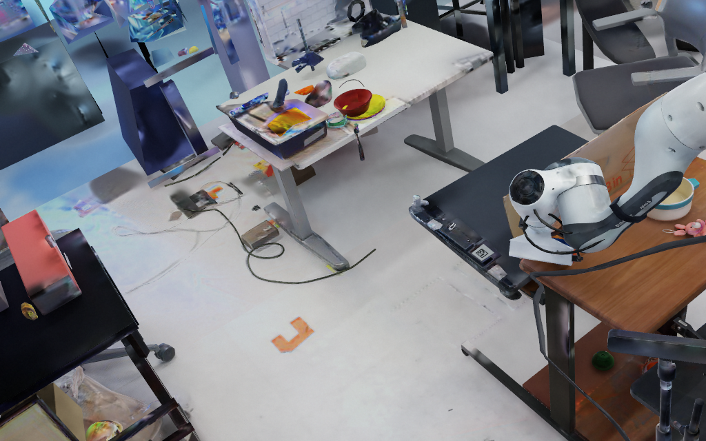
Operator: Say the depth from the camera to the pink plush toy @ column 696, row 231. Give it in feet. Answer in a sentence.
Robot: The distance from the camera to the pink plush toy @ column 696, row 231 comes out to 5.2 feet.
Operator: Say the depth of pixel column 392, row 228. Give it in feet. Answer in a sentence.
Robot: The distance from the camera to pixel column 392, row 228 comes out to 9.9 feet.
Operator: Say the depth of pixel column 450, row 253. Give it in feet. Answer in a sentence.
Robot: The distance from the camera to pixel column 450, row 253 comes out to 9.3 feet.
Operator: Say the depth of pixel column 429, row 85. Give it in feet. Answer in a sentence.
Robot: The distance from the camera to pixel column 429, row 85 comes out to 9.0 feet.
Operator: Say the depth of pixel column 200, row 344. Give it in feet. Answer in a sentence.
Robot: The distance from the camera to pixel column 200, row 344 comes out to 9.1 feet.
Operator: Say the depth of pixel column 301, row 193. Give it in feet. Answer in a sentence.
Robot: The distance from the camera to pixel column 301, row 193 comes out to 11.2 feet.
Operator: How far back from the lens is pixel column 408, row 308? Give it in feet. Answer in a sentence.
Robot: Pixel column 408, row 308 appears at a camera distance of 8.7 feet.
